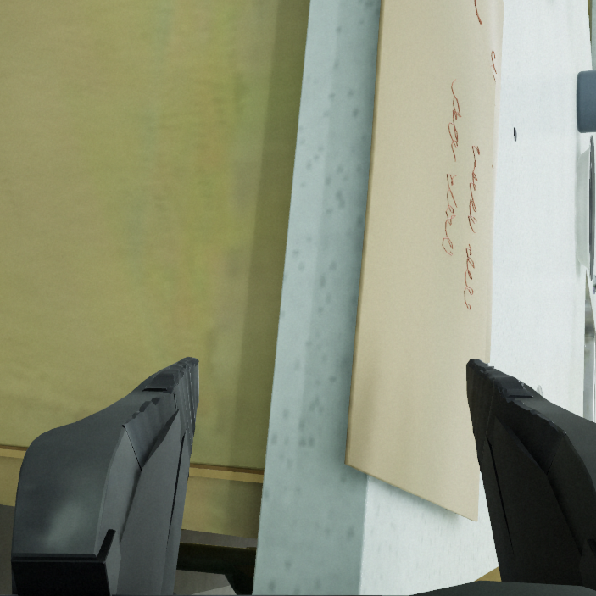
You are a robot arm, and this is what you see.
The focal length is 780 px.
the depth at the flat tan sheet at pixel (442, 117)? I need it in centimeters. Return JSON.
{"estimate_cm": 28}
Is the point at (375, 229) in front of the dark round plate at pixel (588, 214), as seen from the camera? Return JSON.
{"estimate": true}
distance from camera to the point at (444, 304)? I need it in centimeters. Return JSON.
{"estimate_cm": 28}
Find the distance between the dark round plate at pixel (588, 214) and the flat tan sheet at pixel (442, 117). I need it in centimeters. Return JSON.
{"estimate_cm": 92}
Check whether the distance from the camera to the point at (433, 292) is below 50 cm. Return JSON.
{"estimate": true}
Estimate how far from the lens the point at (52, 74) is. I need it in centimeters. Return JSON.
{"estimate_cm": 34}
